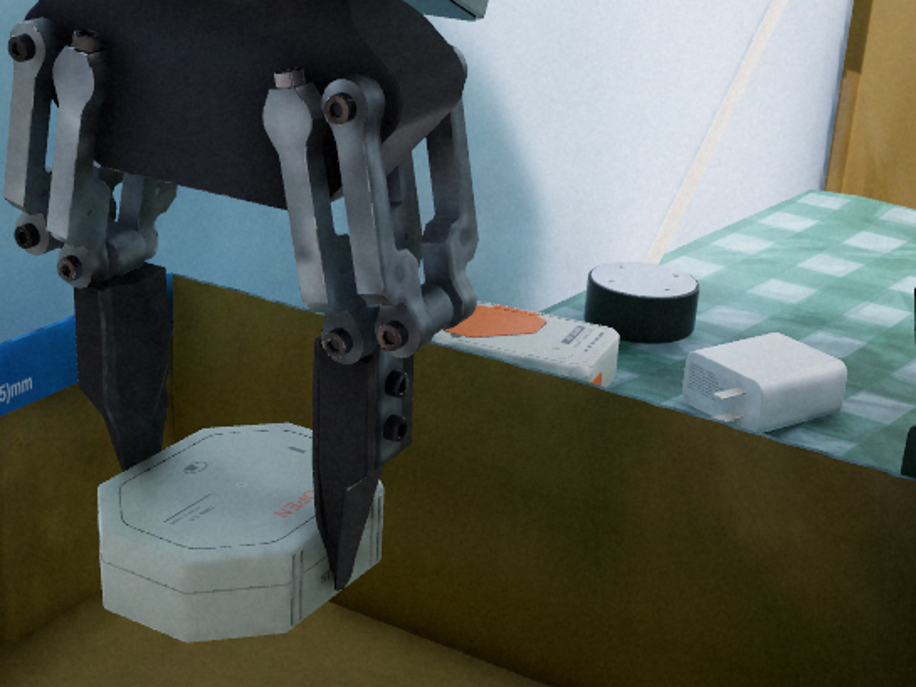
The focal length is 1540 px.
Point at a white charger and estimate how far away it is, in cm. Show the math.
Position in the image: (735, 383)
Edge pixels: (685, 401), (845, 365)
Apparent size = √((845 − 685)² + (401 − 365)²) = 164 px
Real size ≈ 7.9 cm
Depth = focal length × real size ÷ apparent size = 1540 × 7.9 ÷ 164 = 74.2 cm
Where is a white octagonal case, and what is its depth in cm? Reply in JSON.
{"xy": [252, 548], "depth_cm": 32.1}
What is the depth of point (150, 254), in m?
0.349
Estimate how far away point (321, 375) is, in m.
0.310
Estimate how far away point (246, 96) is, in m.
0.293
